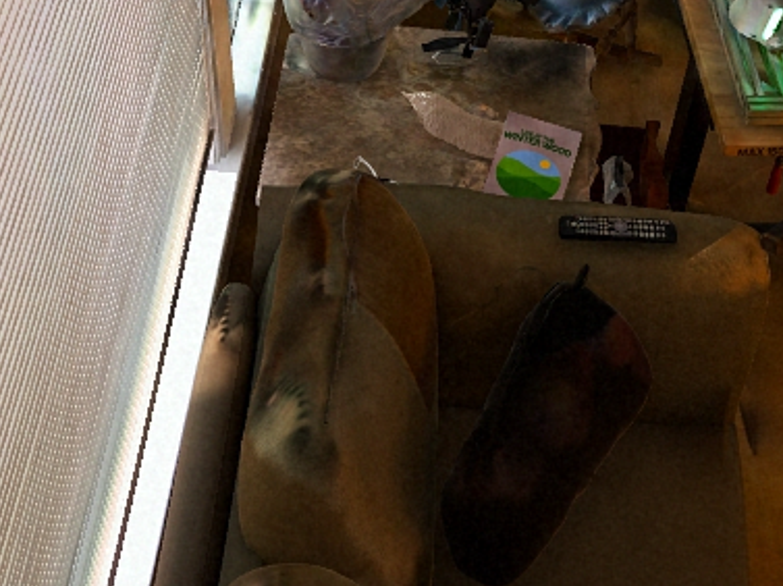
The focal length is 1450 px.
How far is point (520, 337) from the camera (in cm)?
238.8
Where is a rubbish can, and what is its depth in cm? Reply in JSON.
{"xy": [354, 28], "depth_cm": 276.9}
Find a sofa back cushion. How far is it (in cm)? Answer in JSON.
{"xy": [374, 435], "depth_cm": 215.6}
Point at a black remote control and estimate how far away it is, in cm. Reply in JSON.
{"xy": [613, 233], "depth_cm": 252.5}
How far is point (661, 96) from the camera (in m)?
3.806
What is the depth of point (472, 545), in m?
2.206
